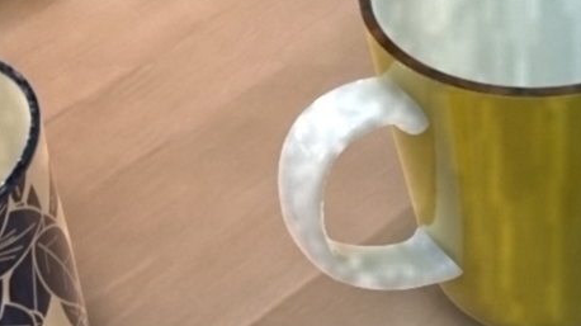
Looking at this photo, what's the depth of the spot at (x=169, y=76) in cm? Roughly is fine.
49 cm

Looking from the camera, how much further away is the spot at (x=258, y=235) than the spot at (x=483, y=175) in cm? Roughly is fine.
11 cm

Calculate the distance from the spot at (x=325, y=296) to the spot at (x=169, y=76). Give it in cm. Roughly is fine.
14 cm

